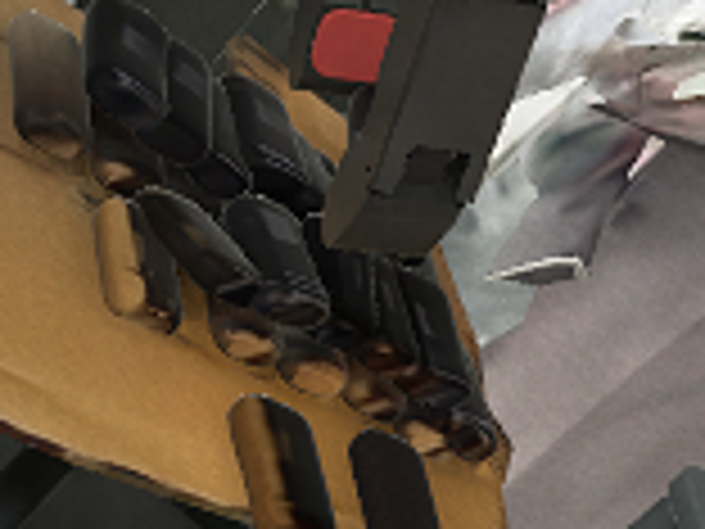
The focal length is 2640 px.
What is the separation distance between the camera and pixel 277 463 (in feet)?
3.742

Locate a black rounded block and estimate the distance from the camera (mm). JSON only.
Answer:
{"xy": [277, 169], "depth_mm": 1254}

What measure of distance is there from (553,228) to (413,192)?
0.629 meters

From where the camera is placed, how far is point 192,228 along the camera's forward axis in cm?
119.6

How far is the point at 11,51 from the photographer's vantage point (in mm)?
1241

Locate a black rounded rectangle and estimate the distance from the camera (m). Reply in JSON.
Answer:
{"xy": [395, 490], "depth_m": 1.190}

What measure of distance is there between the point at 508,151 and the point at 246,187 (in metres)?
0.359

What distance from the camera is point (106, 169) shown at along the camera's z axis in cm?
121.9

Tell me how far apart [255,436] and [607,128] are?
47.7cm

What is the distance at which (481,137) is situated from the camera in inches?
37.38

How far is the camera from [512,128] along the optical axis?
1573 mm

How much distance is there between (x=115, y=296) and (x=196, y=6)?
600mm

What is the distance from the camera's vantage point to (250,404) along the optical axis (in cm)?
116.3

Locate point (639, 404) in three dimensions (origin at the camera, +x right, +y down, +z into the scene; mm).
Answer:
(178, 87, 1628)

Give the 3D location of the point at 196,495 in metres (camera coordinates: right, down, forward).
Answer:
(-0.066, 0.097, 1.117)

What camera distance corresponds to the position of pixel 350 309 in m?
1.218
